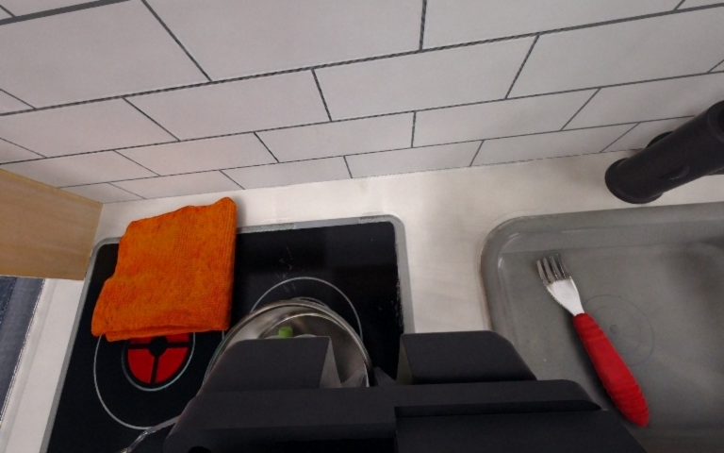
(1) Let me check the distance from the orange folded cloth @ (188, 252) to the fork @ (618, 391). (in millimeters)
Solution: A string stretched from the orange folded cloth @ (188, 252) to the fork @ (618, 391) would measure 359 mm.
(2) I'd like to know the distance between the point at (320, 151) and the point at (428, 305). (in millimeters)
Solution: As the crow flies, the point at (320, 151) to the point at (428, 305) is 136 mm.
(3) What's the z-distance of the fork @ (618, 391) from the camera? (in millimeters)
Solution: Relative to the camera, the fork @ (618, 391) sits at a depth of 200 mm.
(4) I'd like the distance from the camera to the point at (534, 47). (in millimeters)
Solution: By my estimate, the point at (534, 47) is 114 mm from the camera.
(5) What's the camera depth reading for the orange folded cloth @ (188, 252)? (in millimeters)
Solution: The orange folded cloth @ (188, 252) lies at roughly 210 mm from the camera.
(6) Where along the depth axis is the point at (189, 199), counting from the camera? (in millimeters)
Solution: The depth at the point at (189, 199) is 238 mm.
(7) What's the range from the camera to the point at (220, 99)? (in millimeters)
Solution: In this image, the depth of the point at (220, 99) is roughly 134 mm.
